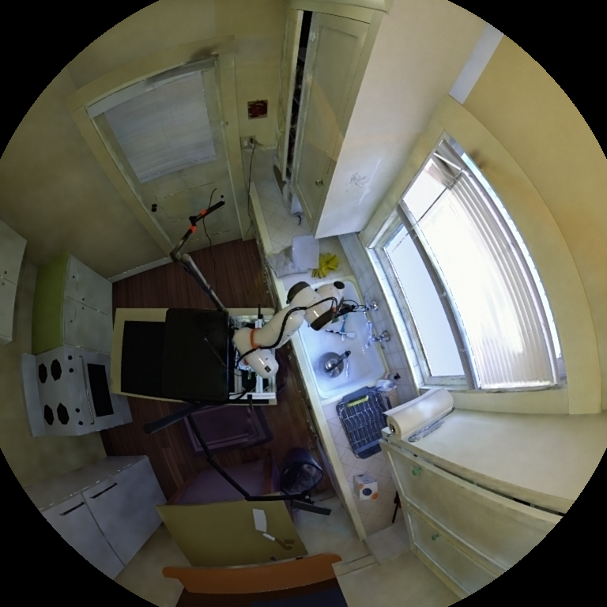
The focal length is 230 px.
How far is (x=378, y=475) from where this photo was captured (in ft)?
3.98

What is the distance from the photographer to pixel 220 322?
1230 millimetres

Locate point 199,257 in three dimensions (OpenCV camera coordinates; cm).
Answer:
(-121.9, -54.2, 249.6)

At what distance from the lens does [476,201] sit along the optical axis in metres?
0.54

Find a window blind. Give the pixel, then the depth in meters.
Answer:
(456, 224), 0.659 meters

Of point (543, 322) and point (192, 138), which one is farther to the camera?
point (192, 138)

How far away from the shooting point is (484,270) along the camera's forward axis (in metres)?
0.60

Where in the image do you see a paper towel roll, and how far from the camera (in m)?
(435,401), 0.782 m

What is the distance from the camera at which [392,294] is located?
1.30 metres

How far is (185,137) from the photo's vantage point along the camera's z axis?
114.4 centimetres

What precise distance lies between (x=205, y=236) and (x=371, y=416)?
2.36 m

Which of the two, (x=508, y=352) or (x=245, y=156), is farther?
(x=245, y=156)

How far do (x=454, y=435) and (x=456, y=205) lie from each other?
824 millimetres

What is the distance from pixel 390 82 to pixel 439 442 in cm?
118.9

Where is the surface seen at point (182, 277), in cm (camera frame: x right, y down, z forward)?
(-138.3, -29.5, 240.3)

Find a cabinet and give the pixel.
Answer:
(450, 507)

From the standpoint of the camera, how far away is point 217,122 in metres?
1.15

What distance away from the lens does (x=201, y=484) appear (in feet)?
4.86

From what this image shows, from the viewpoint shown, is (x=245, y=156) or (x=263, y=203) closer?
(x=245, y=156)

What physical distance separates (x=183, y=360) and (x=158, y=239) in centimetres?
152.0
